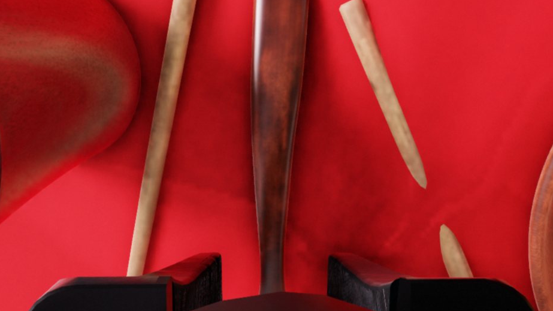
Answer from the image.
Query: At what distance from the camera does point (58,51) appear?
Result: 11.0 centimeters
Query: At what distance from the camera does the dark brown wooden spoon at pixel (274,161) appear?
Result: 14.3 centimeters
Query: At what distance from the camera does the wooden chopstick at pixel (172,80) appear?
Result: 15.0 centimeters
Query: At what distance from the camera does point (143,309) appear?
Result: 7.9 centimeters
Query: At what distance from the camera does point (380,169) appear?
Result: 14.9 centimeters
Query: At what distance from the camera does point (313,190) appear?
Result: 15.8 centimeters
